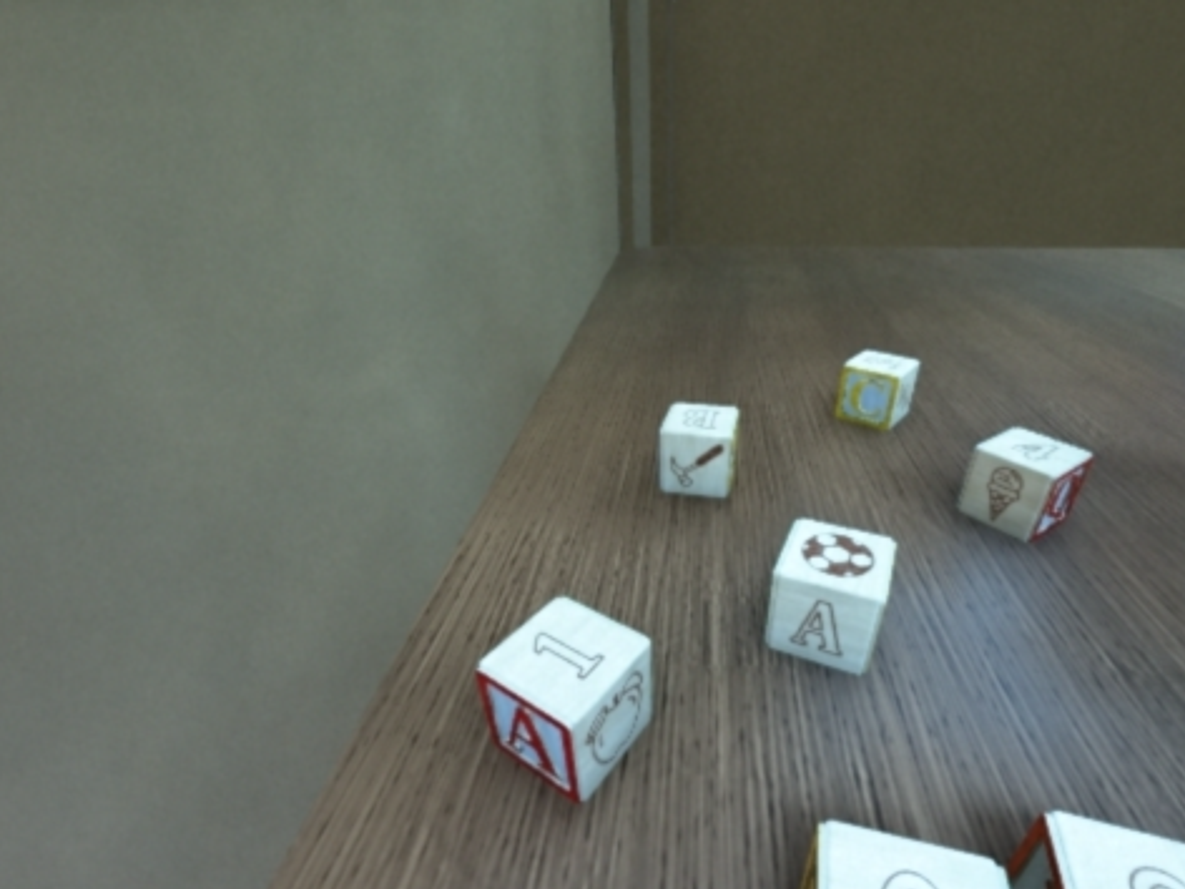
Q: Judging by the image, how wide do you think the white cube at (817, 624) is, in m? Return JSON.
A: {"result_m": 0.030}
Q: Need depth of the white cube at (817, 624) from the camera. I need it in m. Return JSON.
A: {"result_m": 0.162}
